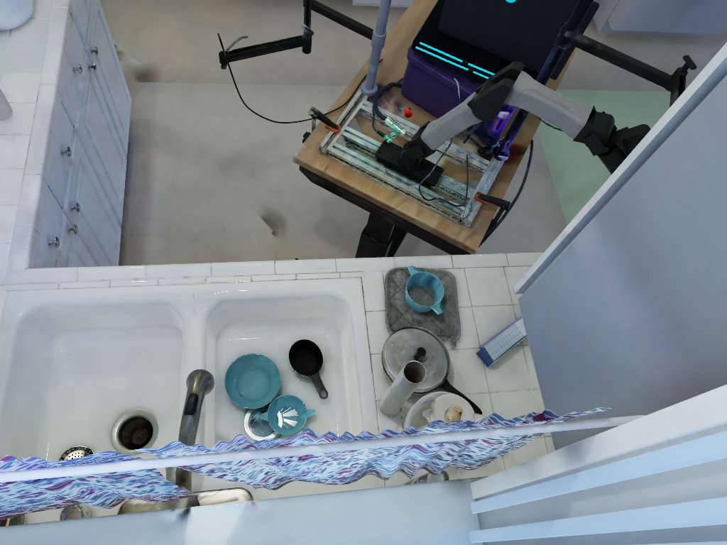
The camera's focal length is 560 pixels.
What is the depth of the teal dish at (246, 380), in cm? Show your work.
Actual size ≈ 14.3 cm
Opposite edges: (224, 381), (280, 381)
Apparent size = 280 − 224 = 56 px
Distance from the camera = focal length × actual size ÷ apparent size = 560 × 14.3 ÷ 56 = 143.0 cm
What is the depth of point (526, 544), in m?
0.708
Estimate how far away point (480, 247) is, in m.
2.638
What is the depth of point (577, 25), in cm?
129.5
